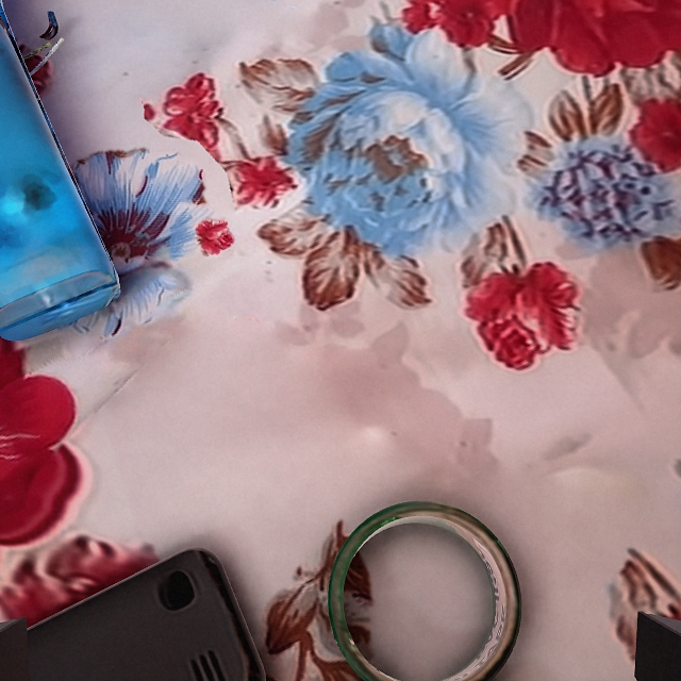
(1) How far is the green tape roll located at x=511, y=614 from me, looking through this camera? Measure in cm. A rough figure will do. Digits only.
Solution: 21
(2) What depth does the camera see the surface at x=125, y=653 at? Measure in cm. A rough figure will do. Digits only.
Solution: 21
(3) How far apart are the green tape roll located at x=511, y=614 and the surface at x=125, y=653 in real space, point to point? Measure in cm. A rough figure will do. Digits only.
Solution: 10
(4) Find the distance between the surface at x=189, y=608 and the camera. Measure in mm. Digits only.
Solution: 213
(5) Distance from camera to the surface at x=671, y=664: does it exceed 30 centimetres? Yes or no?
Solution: no
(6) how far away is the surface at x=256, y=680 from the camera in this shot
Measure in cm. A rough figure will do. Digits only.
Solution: 21
